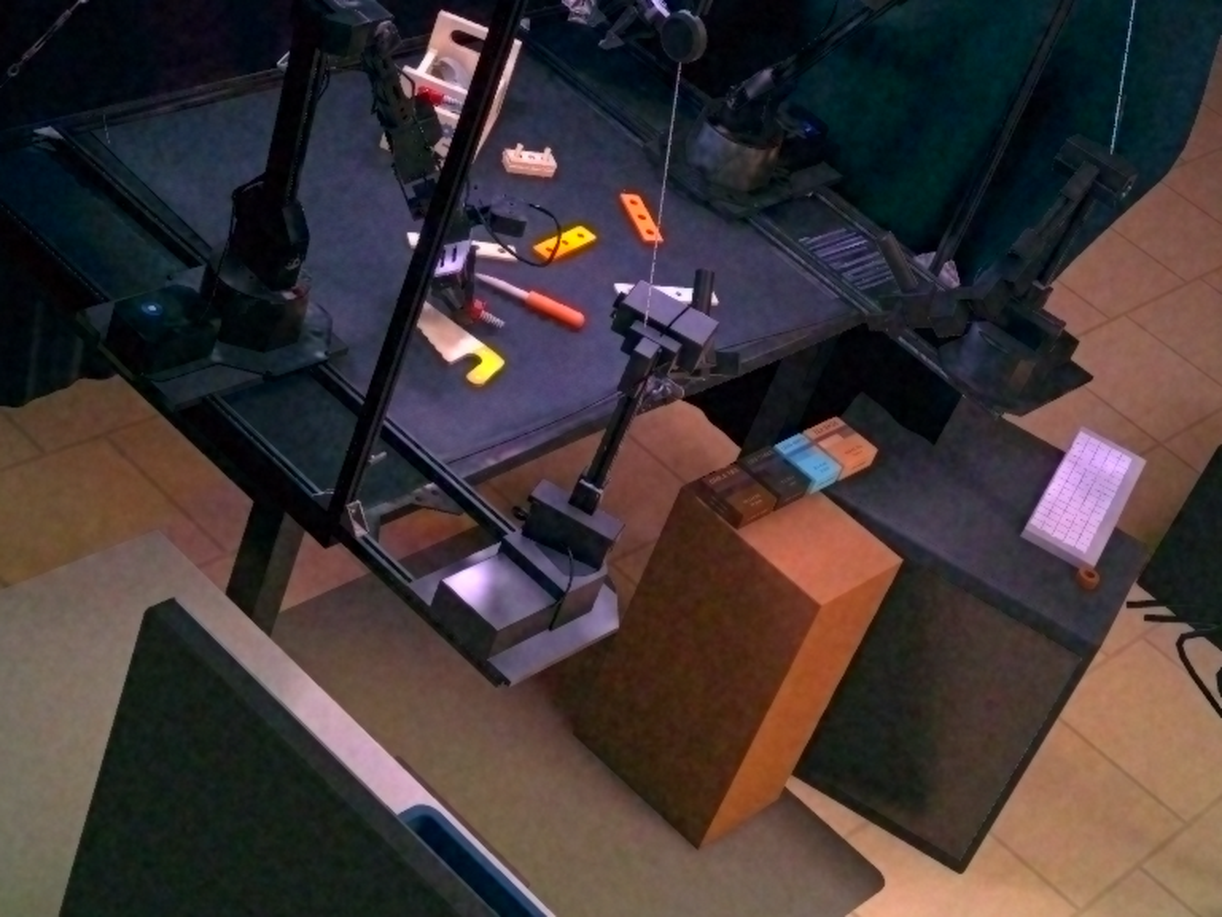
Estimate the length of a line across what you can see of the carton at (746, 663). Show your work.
Physical span: about 33.4 cm
Opposite edges: (630, 602), (827, 706)
Span in pixels = sqrt((827 - 630)^2 + (706 - 602)^2) = 223 px
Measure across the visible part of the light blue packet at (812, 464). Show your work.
Physical span: about 8.8 cm
Opposite edges: (792, 437), (828, 485)
Span in pixels = sqrt((828 - 792)^2 + (485 - 437)^2) = 60 px
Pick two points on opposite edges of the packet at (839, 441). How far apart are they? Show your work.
Physical span: about 8.9 cm
Opposite edges: (825, 422), (860, 469)
Span in pixels = sqrt((860 - 825)^2 + (469 - 422)^2) = 59 px
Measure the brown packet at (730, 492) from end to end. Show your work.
Physical span: about 9.3 cm
Opposite edges: (709, 474), (760, 517)
Span in pixels = sqrt((760 - 709)^2 + (517 - 474)^2) = 67 px
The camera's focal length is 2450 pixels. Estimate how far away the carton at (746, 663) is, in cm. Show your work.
Depth = focal length * physical span / span in pixels = 2450 * 33.4 / 223 = 367.0 cm
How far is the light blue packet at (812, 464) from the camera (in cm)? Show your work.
Depth = focal length * physical span / span in pixels = 2450 * 8.8 / 60 = 359.3 cm
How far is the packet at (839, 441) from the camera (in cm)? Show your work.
Depth = focal length * physical span / span in pixels = 2450 * 8.9 / 59 = 369.6 cm
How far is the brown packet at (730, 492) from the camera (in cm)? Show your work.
Depth = focal length * physical span / span in pixels = 2450 * 9.3 / 67 = 340.1 cm
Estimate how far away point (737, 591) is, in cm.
341.0
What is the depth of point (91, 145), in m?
3.14
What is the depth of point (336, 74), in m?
3.48
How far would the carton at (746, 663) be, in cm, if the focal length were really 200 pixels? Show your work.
Depth = focal length * physical span / span in pixels = 200 * 33.4 / 223 = 30.0 cm
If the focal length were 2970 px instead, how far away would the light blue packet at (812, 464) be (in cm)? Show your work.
Depth = focal length * physical span / span in pixels = 2970 * 8.8 / 60 = 435.6 cm
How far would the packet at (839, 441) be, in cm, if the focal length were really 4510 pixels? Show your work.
Depth = focal length * physical span / span in pixels = 4510 * 8.9 / 59 = 680.3 cm
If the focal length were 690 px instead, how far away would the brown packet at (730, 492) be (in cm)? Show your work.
Depth = focal length * physical span / span in pixels = 690 * 9.3 / 67 = 95.8 cm
